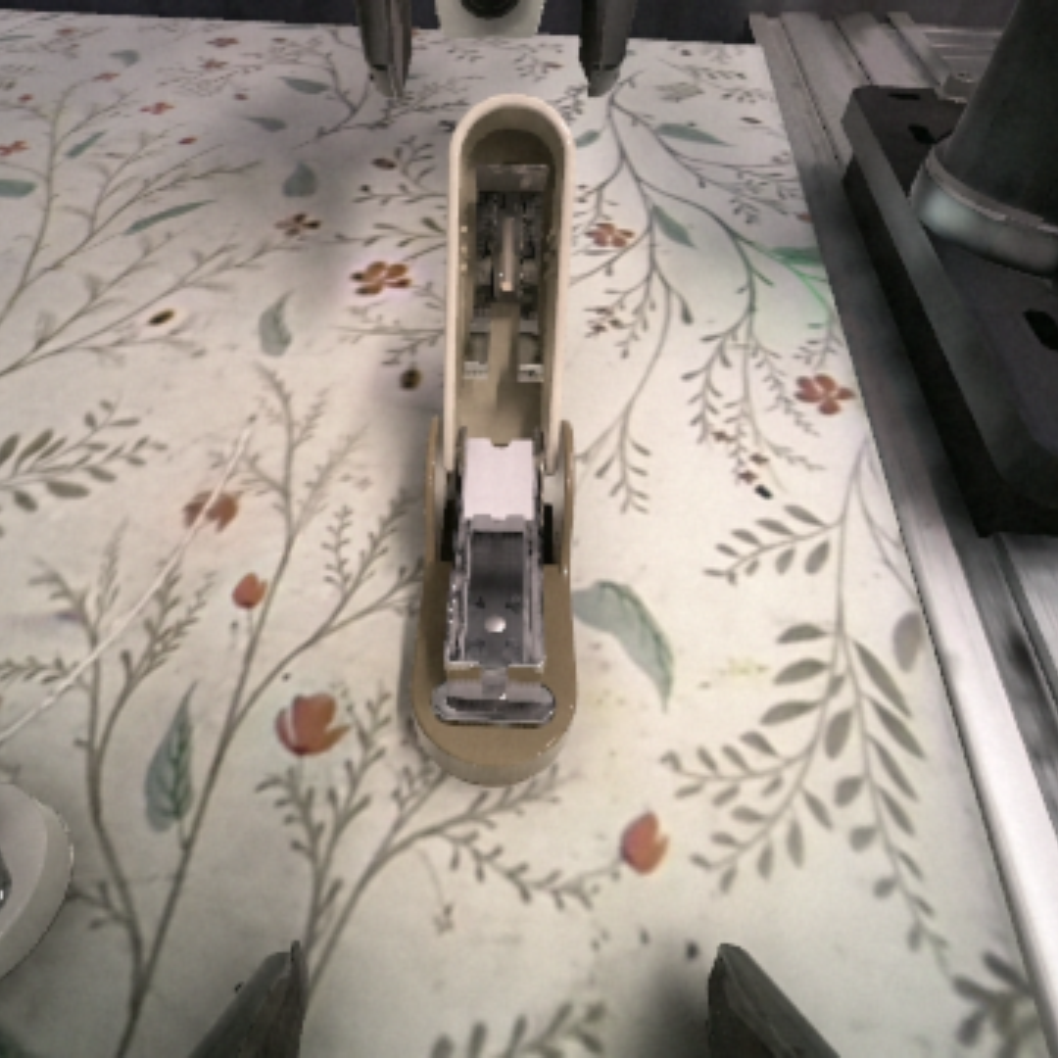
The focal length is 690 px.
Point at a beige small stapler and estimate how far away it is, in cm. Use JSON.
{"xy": [498, 542], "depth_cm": 12.4}
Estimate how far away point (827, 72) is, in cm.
33.9
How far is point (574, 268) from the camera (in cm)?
21.4
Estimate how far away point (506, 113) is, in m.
0.116
